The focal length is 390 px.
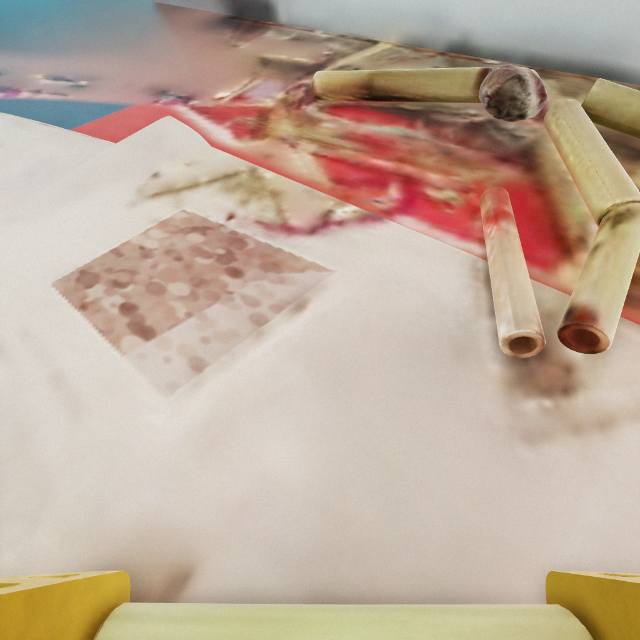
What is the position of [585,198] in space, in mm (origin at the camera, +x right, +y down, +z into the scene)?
(93, -43, 136)

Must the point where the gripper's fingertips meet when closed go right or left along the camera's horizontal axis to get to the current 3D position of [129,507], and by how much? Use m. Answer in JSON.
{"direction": "left", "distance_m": 0.051}

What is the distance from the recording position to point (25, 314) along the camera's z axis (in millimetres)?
140

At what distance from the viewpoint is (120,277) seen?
5.90 inches

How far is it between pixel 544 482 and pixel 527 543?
16 millimetres

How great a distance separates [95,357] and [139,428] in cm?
3.3

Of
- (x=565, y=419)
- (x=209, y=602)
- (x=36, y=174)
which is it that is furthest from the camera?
(x=36, y=174)

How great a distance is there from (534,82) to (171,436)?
0.674 feet

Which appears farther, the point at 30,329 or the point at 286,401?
the point at 30,329

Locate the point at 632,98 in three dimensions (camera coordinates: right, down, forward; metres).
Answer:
(0.139, -0.099, 0.174)

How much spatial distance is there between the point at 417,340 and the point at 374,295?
0.023 meters

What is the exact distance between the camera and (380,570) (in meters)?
0.087

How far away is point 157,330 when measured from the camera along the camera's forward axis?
133mm

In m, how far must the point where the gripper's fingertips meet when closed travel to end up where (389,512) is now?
0.032

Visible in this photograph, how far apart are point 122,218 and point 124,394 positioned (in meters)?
0.092

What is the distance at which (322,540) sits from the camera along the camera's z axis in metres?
0.092

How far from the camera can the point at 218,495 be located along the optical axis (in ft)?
0.324

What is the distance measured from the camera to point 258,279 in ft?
0.481

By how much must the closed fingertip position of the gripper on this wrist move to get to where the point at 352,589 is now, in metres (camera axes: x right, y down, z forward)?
(0.004, 0.011, 0.019)

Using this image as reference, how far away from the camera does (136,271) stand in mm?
152

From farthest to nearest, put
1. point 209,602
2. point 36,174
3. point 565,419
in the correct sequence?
1. point 36,174
2. point 565,419
3. point 209,602

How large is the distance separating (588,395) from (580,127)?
103 mm

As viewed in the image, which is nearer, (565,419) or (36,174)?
(565,419)

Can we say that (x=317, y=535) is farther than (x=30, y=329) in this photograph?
No

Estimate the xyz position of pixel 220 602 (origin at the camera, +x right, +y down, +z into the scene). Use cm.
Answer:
(-2.2, 6.2, 8.5)

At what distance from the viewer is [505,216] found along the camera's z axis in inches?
5.71
